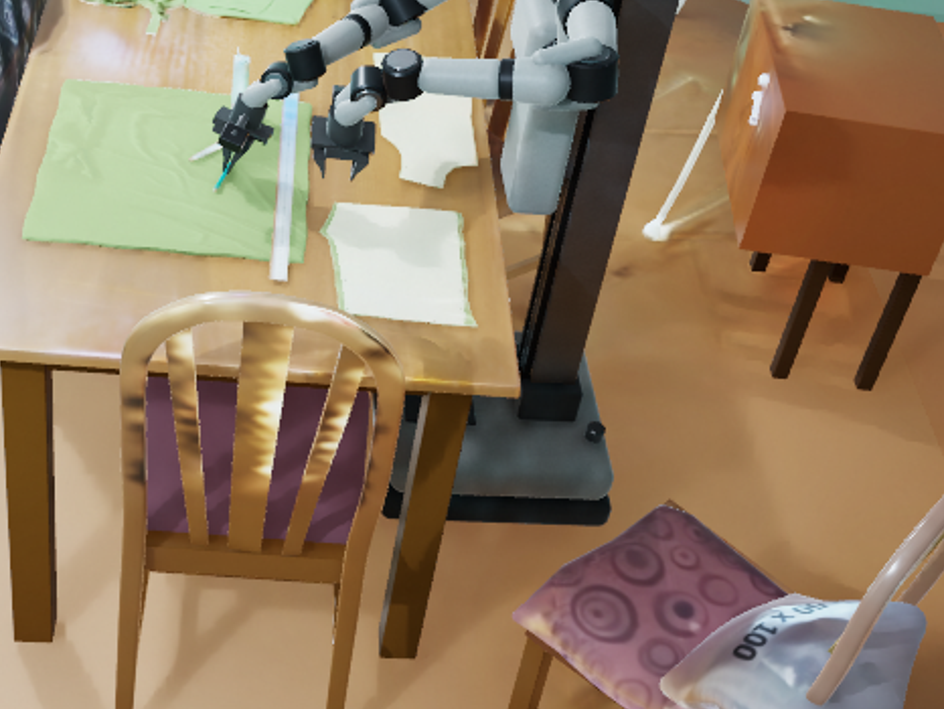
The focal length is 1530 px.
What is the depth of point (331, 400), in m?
2.24
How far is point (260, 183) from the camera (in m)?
2.73
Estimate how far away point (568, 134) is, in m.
2.77
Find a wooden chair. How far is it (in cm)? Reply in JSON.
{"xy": [292, 517], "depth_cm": 246.9}
